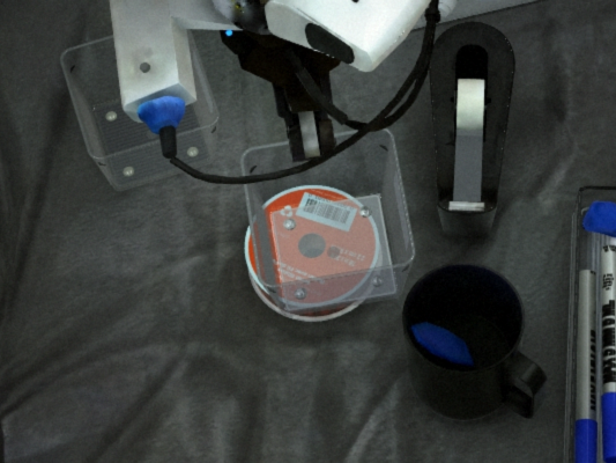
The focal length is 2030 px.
Of the two, pixel (355, 138) and the marker @ (610, 288), which is closest to the camera? Format: JSON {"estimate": "pixel (355, 138)"}
Identify the one closer to the camera: pixel (276, 449) or pixel (381, 116). Format: JSON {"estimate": "pixel (381, 116)"}
Identify whichever of the black mug @ (481, 308) and pixel (324, 1) lies farther from the camera. Format: JSON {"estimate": "black mug @ (481, 308)"}
Guess how far pixel (97, 358) is from the lens. (Unit: m) Format: JSON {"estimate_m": 1.48}
